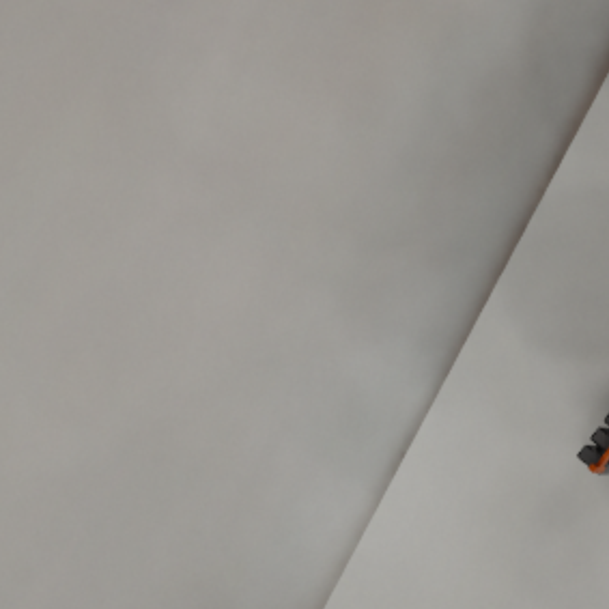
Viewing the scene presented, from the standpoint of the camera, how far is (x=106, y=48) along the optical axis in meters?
1.021

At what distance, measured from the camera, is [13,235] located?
103.1 cm

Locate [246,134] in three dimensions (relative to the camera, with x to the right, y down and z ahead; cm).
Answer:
(-4.3, -12.4, 119.1)

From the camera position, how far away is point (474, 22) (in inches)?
54.67

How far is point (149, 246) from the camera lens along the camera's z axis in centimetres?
115.7

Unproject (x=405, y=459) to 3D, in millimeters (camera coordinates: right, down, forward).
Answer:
(105, 161, 1688)

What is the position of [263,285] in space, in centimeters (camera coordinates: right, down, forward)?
(-3.3, -1.5, 131.0)

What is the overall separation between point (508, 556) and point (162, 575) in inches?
15.64

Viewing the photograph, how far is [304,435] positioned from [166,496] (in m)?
0.195

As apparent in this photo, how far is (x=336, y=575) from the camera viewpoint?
5.617 ft

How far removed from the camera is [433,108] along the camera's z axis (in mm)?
1401

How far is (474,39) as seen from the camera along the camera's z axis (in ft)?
4.602

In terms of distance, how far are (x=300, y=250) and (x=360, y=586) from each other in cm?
50.5

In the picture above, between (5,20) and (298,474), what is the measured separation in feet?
2.259

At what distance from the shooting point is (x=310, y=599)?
1687mm

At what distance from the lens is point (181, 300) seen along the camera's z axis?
122.4 centimetres
